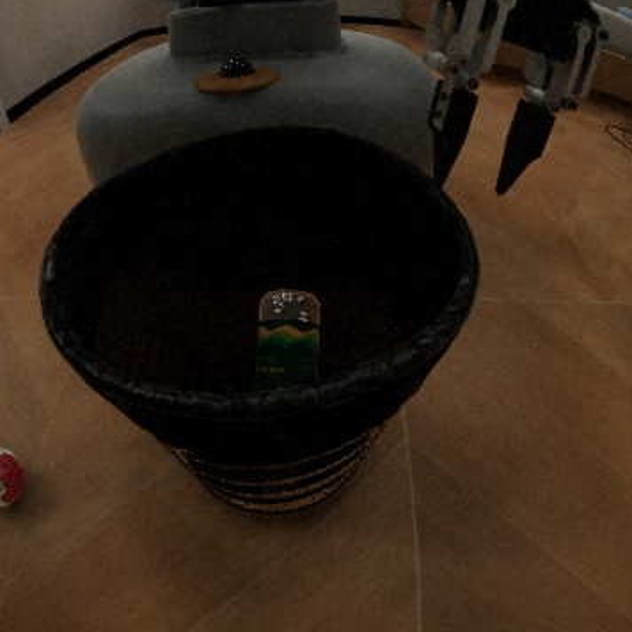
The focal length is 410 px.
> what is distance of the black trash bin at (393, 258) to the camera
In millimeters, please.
293 millimetres
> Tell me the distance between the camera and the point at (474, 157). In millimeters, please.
852 millimetres
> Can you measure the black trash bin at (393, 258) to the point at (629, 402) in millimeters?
424 millimetres
